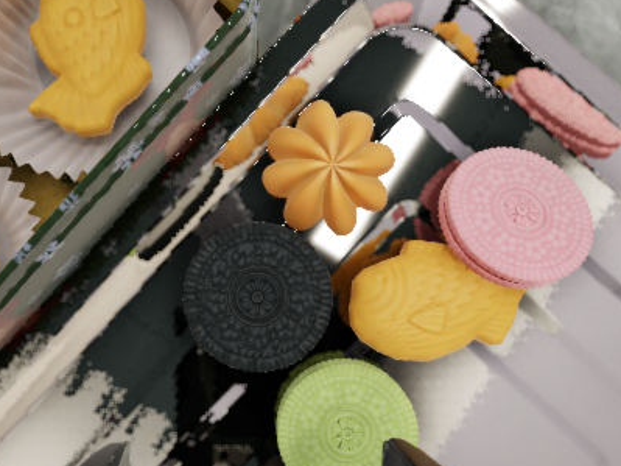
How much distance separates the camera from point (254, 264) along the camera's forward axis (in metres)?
0.172

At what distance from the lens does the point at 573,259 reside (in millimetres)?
172

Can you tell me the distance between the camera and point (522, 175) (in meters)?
0.180

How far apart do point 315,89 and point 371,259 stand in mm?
59

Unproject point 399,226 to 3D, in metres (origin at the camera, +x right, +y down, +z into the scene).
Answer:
(0.028, -0.002, 0.189)

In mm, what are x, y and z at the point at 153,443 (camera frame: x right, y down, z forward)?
(-53, 70, 181)

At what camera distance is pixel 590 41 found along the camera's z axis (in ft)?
0.642

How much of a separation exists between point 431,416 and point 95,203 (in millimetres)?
127

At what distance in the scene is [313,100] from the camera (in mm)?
186

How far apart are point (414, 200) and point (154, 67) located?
97 mm

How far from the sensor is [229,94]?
172 millimetres

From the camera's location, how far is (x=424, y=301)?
0.553 feet

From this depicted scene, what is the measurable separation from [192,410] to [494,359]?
0.330 feet

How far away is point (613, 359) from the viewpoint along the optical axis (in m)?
0.194
